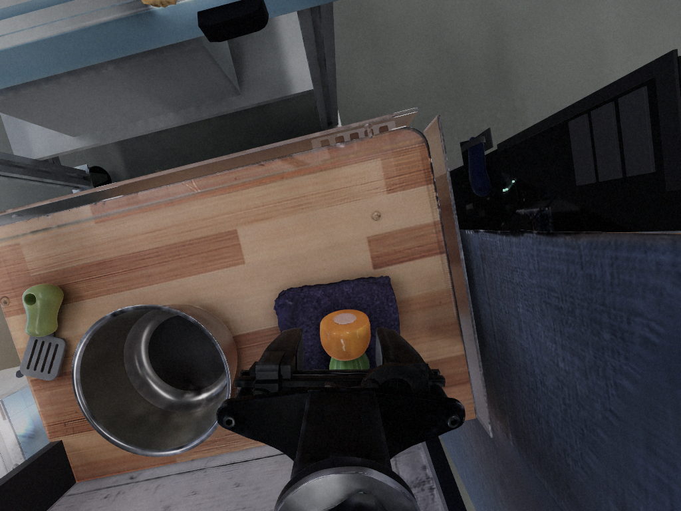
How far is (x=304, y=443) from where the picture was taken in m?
0.08

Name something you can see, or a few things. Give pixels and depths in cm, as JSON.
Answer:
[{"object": "orange vegetable", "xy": [349, 348], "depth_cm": 18.5}, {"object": "spatula", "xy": [40, 299], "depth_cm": 22.0}, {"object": "silver metal bowl", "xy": [157, 370], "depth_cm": 24.5}]

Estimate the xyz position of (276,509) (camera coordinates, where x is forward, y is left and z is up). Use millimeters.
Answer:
(67, 16, -62)

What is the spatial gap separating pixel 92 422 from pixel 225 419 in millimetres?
175

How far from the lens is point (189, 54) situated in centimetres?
39.8

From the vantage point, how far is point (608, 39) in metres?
0.69

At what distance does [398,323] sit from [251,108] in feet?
2.38

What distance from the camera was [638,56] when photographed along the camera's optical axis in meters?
0.70

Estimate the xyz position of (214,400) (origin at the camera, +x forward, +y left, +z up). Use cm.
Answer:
(23.8, 11.1, -12.7)

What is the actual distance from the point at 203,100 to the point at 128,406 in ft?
1.72

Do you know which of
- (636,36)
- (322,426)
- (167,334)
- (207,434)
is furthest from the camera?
(636,36)

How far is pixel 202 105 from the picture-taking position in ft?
1.76

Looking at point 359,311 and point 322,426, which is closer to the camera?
point 322,426

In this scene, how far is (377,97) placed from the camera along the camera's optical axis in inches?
28.13

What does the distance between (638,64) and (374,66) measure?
680 mm

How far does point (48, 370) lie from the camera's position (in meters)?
0.24

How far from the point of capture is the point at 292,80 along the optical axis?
531 mm

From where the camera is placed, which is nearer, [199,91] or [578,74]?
[199,91]
